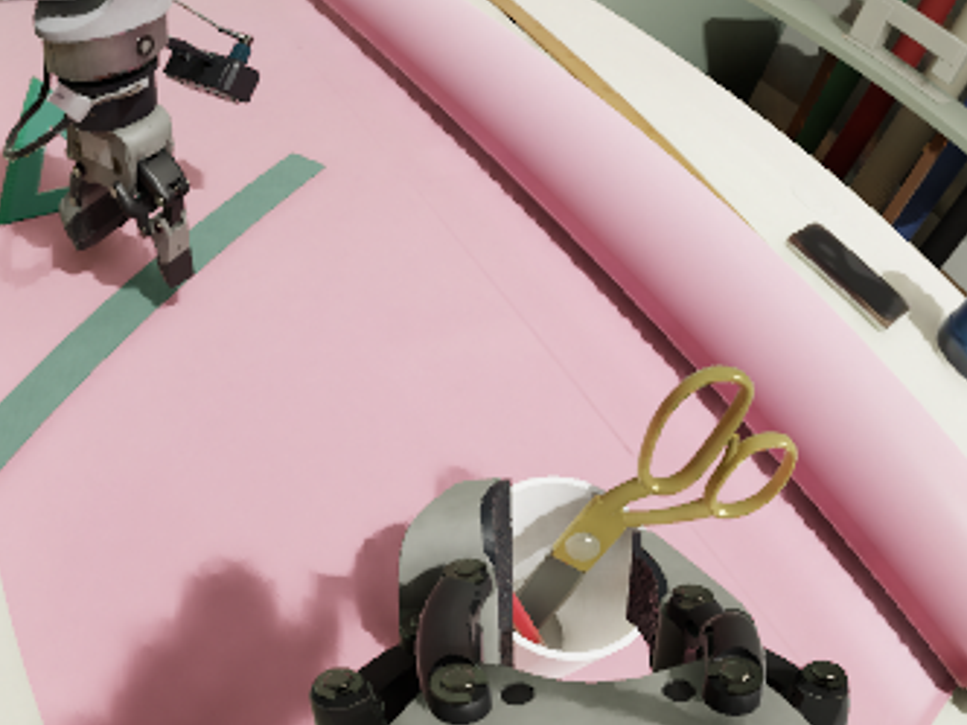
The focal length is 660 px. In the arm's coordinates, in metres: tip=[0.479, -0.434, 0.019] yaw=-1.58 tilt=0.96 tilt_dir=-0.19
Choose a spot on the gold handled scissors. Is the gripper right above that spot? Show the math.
Gold handled scissors: at (534, 589)
Going straight down, the gripper lands at: (508, 630)
Offset right in the picture ≈ 0.021 m
Offset up in the picture ≈ 0.036 m
Picture right, in the arm's axes = (cos(yaw), sin(yaw)) = (cos(-1.58), sin(-1.58)) = (-0.009, -1.000)
Picture up, in the arm's axes = (-sin(yaw), cos(yaw)) = (1.000, -0.009)
Move = offset right · picture right + offset up · picture up = 0.021 · (-0.009, -1.000) + 0.036 · (1.000, -0.009) = (0.036, -0.021) m
Goal = tip + move = (0.479, -0.434) + (0.036, -0.021) = (0.515, -0.455) m
Distance to move = √(0.036² + (-0.021)²) = 0.042 m
Lined up (within 0.02 m)? 0.042 ≥ 0.02, so no
